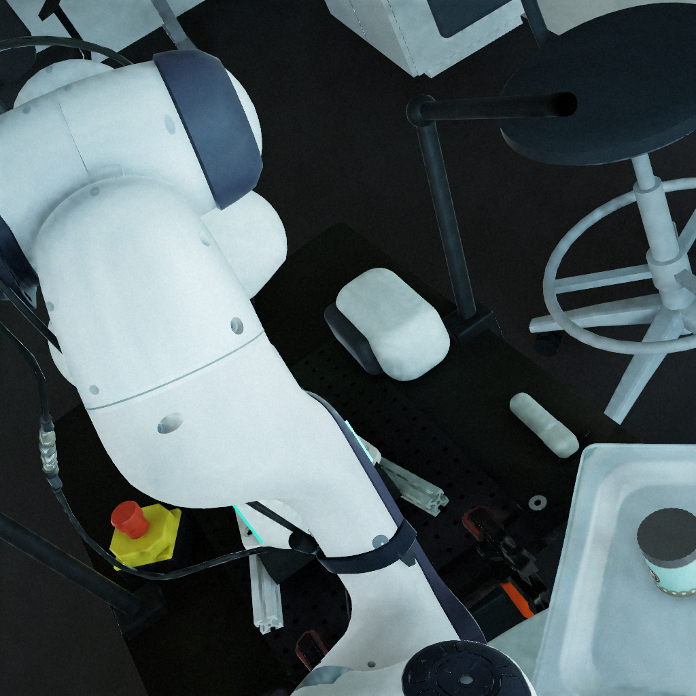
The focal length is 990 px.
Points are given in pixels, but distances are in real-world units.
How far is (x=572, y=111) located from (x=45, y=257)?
56.2 cm

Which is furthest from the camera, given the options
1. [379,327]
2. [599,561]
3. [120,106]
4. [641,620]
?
[379,327]

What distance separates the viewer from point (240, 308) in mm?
545

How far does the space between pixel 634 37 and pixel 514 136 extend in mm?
279

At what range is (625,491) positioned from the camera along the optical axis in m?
0.859

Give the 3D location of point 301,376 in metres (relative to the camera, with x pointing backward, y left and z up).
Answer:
(-1.388, 0.065, -0.040)

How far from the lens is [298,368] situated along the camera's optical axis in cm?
140.4

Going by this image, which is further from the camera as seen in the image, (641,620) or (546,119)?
(546,119)

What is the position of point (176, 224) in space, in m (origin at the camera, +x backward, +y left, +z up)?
(-0.529, 0.092, 0.066)

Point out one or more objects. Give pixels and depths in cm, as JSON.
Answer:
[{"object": "off-white rounded bar", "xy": [558, 440], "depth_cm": 110.1}, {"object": "white rounded box", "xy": [378, 342], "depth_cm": 126.3}]

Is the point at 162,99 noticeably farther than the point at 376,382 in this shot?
No

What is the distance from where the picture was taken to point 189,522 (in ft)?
4.138

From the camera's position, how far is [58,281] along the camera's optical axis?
20.54 inches

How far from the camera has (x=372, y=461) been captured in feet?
3.750

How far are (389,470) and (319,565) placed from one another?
0.137 metres

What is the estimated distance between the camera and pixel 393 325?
1.265 m

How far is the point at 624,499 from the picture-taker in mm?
854

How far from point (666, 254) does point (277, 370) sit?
4.976ft
